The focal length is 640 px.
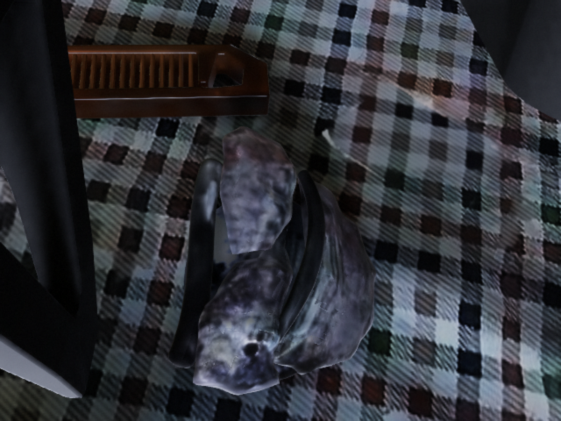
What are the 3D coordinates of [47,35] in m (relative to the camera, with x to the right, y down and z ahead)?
(-0.031, -0.024, 0.087)

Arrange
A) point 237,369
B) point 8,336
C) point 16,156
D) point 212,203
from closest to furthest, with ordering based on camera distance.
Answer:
1. point 8,336
2. point 16,156
3. point 237,369
4. point 212,203

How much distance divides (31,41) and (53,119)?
0.011 metres

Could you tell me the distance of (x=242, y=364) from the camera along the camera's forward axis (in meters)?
0.153

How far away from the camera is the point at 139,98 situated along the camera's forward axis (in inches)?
8.03

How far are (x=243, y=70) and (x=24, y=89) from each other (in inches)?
5.18

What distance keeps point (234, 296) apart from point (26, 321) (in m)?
0.084

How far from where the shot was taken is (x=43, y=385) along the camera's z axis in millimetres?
93

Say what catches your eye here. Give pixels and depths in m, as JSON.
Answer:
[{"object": "grey patterned hair tie", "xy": [241, 267], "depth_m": 0.167}, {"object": "brown comb", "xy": [116, 84], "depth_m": 0.215}]

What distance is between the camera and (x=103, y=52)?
0.695ft

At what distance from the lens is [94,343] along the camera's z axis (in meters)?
0.110

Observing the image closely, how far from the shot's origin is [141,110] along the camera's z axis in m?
0.209

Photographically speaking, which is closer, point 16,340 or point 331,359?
point 16,340

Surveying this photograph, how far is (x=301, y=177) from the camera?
18.4 centimetres

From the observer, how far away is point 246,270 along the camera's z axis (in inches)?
6.50

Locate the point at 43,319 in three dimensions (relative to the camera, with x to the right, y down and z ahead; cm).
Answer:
(-3.0, 1.4, 8.2)

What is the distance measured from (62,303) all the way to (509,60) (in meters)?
0.080

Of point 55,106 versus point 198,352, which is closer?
point 55,106
